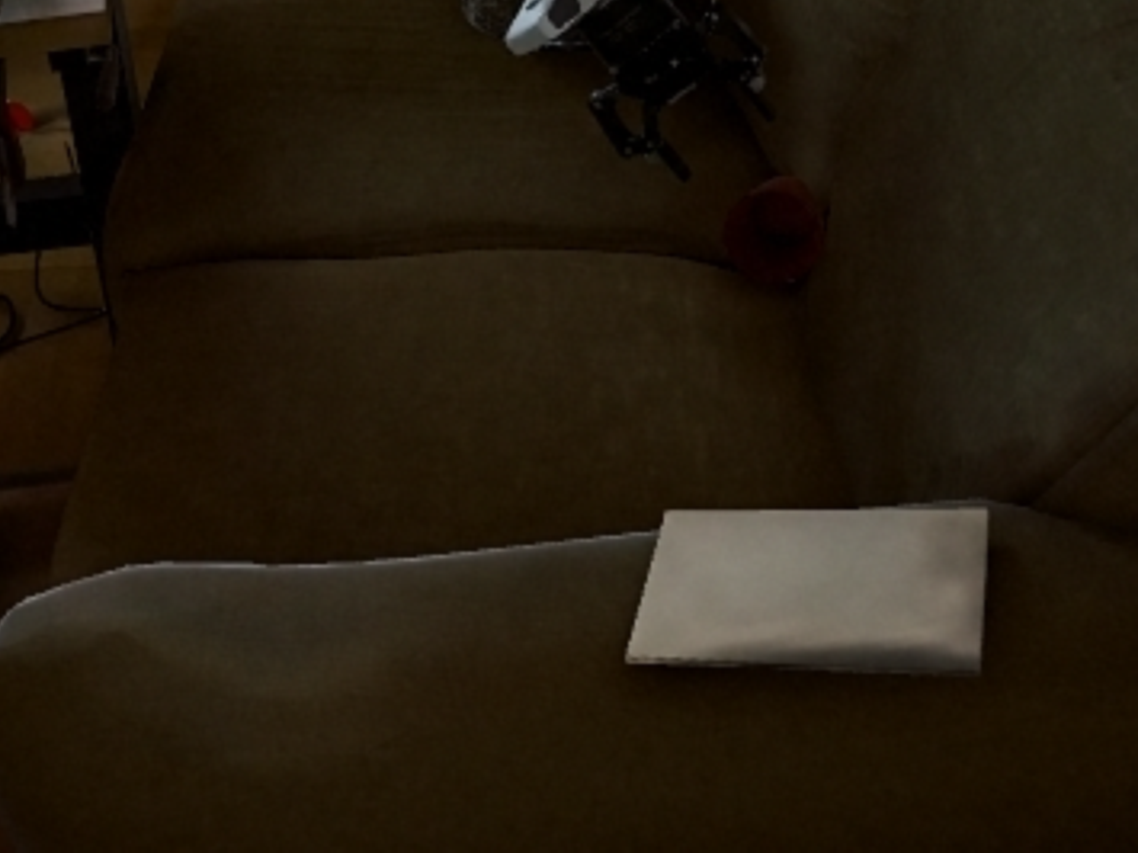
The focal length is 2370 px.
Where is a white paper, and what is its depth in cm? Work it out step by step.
Location: (761, 565)
Endpoints: (648, 580), (983, 593)
Size in pixels = √((983 - 648)² + (593 - 580)²) = 335 px
Physical size ≈ 17.8 cm
Depth = focal length × physical size / size in pixels = 2370 × 17.8 / 335 = 125.9 cm
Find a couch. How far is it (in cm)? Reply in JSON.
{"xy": [1049, 203], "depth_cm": 142.0}
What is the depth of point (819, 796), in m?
1.254
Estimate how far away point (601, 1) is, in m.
1.930
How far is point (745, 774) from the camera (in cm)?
125.3
